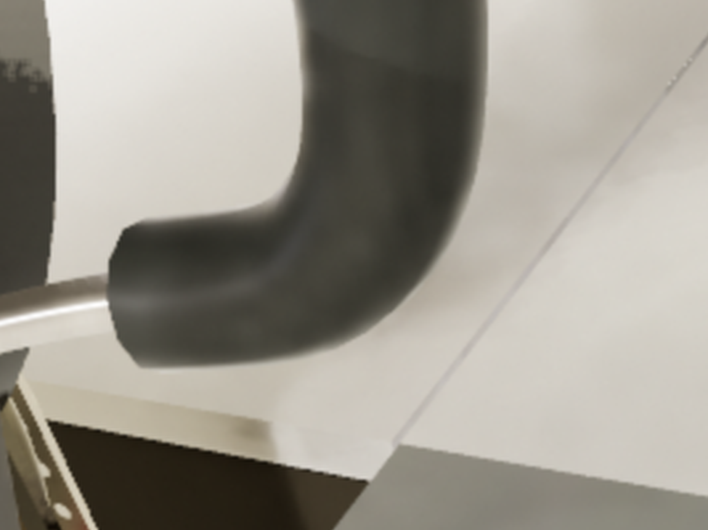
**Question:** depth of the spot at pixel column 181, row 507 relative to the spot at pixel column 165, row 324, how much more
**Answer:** 0.389 m

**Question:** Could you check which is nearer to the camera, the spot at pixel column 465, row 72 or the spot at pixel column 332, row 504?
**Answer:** The spot at pixel column 465, row 72

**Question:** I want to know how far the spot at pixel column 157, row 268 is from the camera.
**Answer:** 0.111 m

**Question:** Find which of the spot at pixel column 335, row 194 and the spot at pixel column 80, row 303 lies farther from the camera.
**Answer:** The spot at pixel column 80, row 303

